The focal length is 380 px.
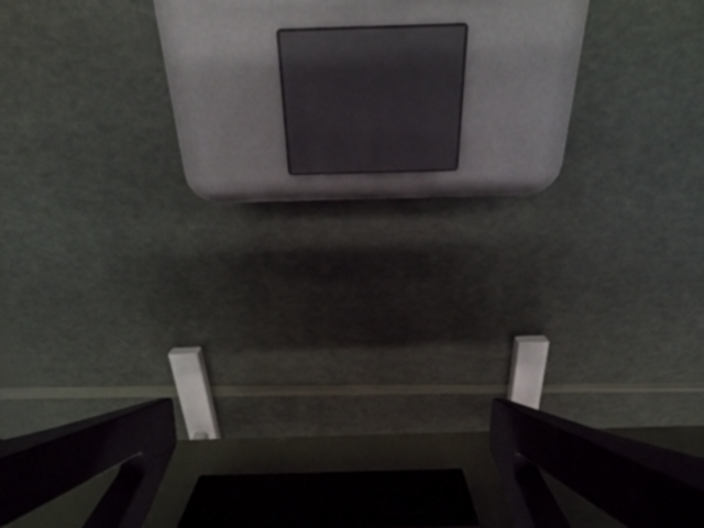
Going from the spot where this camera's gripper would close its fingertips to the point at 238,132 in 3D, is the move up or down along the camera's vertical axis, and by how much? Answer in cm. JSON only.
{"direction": "up", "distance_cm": 19.2}

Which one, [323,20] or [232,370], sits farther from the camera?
[232,370]

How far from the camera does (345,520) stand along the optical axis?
90mm

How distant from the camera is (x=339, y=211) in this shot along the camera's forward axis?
2.183ft

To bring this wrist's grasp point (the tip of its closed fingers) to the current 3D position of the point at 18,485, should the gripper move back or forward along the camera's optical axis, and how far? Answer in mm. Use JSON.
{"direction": "back", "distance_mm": 46}

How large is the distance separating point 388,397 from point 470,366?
18.3 cm

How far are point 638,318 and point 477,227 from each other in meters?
0.380

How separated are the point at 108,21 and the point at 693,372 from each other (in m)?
1.237

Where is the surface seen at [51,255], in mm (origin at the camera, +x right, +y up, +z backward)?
(-557, 15, -699)

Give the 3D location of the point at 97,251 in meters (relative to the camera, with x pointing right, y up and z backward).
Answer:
(-0.468, 0.023, -0.695)

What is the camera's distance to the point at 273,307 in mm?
733

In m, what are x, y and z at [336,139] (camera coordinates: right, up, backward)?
(-0.018, 0.141, -0.428)

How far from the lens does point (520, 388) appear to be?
758 millimetres

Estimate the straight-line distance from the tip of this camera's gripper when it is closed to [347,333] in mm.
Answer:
658

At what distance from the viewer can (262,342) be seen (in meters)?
0.761

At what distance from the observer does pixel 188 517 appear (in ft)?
0.302

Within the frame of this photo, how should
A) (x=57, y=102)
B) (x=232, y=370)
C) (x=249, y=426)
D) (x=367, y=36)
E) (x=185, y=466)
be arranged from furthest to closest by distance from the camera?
(x=249, y=426), (x=232, y=370), (x=57, y=102), (x=367, y=36), (x=185, y=466)

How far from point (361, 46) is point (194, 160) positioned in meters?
0.228

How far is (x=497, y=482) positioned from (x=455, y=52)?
0.408 meters

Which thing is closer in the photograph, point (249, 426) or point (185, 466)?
point (185, 466)

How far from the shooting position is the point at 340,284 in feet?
2.344

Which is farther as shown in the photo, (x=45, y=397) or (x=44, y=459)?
(x=45, y=397)

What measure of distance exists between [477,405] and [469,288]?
0.279 m

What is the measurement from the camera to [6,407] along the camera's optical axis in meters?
0.824

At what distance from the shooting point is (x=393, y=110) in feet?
1.368

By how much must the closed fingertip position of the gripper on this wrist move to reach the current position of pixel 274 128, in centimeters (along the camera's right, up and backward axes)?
(-8.3, 19.7, -32.9)

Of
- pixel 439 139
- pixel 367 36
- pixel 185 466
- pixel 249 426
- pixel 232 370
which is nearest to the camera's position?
pixel 185 466
